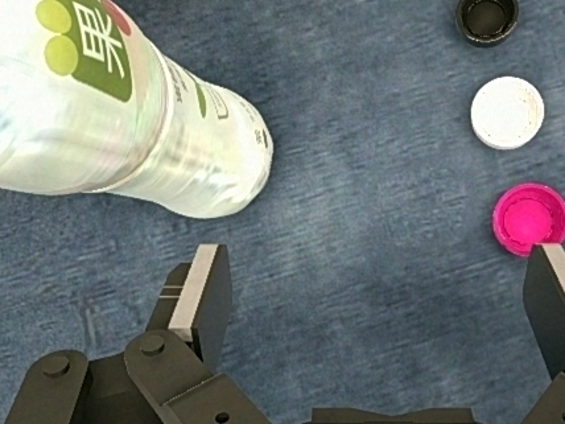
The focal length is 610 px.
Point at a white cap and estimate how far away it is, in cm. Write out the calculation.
Location: (504, 107)
Endpoints: (507, 76), (507, 149)
Span in the image = 149 - 76 = 73 px
True span ~ 3.4 cm
Distance = focal length * true span / span in the image = 610 * 3.4 / 73 = 28.4 cm
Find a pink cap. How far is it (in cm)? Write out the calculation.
Location: (532, 209)
Endpoints: (495, 232), (564, 204)
Span in the image = sqrt((564 - 495)**2 + (232 - 204)**2) = 74 px
True span ~ 3.3 cm
Distance = focal length * true span / span in the image = 610 * 3.3 / 74 = 27.2 cm
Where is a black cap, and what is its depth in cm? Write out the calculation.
Location: (491, 4)
Endpoints: (455, 15), (518, 15)
Span in the image = 518 - 455 = 63 px
True span ~ 2.9 cm
Distance = focal length * true span / span in the image = 610 * 2.9 / 63 = 28.1 cm
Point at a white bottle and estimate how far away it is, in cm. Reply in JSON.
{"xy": [71, 90], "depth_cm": 14.7}
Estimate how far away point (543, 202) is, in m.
0.284
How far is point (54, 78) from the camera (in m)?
0.142
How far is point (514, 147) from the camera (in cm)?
28.6
